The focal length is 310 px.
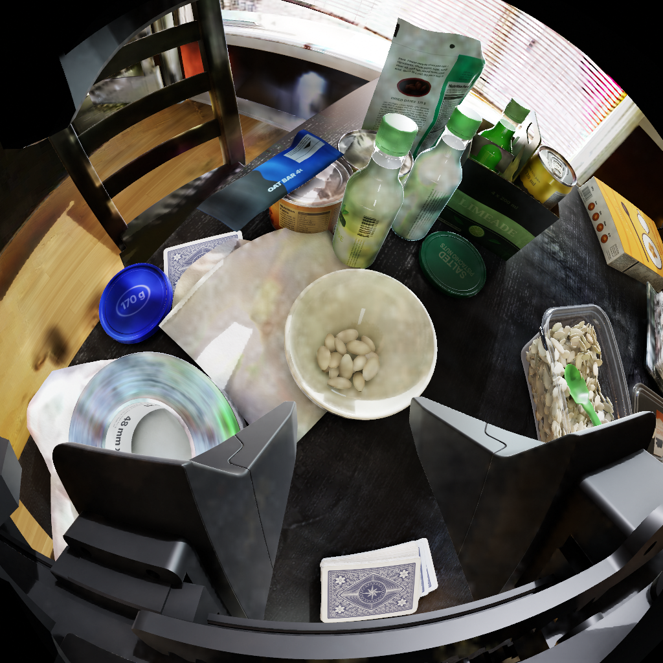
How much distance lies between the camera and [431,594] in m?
0.22

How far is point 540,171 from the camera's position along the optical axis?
0.23 m

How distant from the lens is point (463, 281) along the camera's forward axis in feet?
1.06

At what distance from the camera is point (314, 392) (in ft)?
0.75

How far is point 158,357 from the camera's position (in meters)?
0.21

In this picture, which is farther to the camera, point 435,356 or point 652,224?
point 652,224

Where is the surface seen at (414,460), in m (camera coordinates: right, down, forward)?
(0.076, 0.118, 0.261)

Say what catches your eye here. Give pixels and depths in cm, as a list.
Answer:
- green round lid [467, 277]: 32.7 cm
- snack packet [292, 164]: 26.2 cm
- bowl [402, 318]: 26.0 cm
- chair [169, 217]: 63.6 cm
- green box [491, 225]: 31.6 cm
- green capped bottle [364, 191]: 21.6 cm

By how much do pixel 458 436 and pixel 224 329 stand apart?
237 millimetres

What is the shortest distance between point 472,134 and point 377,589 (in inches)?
15.54

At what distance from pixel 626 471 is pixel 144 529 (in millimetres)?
83

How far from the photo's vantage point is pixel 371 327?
0.909 ft

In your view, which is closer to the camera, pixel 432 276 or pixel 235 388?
pixel 235 388

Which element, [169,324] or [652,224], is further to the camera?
[652,224]

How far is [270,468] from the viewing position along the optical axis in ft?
0.23

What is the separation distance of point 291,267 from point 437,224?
19.4cm

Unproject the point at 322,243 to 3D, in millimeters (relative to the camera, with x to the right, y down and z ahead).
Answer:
(-9, -88, 303)

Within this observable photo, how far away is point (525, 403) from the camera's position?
0.967 ft
